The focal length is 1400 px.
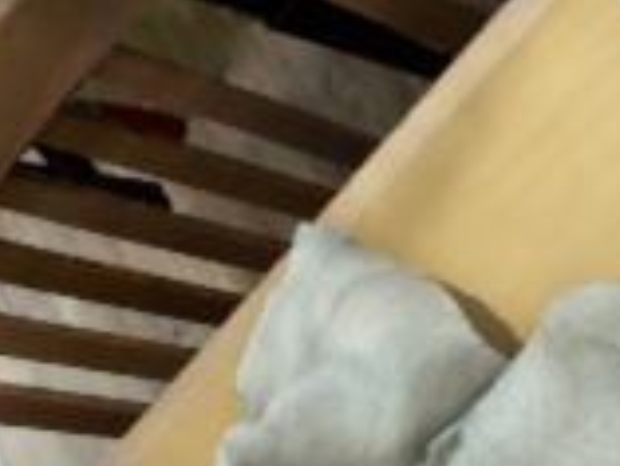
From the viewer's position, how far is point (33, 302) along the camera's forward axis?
197.0cm

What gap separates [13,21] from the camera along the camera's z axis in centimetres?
62.4

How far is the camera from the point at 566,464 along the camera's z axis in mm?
501

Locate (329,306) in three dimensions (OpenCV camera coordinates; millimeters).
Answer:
(8, 28, 545)

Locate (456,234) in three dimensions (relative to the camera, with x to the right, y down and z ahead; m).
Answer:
(0.059, 0.001, 0.569)

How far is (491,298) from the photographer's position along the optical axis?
0.554 m

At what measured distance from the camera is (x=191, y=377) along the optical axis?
0.663m

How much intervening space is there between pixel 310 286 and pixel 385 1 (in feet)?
0.529

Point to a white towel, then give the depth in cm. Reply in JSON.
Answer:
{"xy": [337, 432], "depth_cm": 52.5}

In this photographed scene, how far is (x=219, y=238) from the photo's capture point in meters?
0.797

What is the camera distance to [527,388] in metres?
0.514

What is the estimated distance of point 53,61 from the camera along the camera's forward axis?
0.649m

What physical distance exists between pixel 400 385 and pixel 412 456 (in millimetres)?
29

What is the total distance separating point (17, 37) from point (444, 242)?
0.707 ft
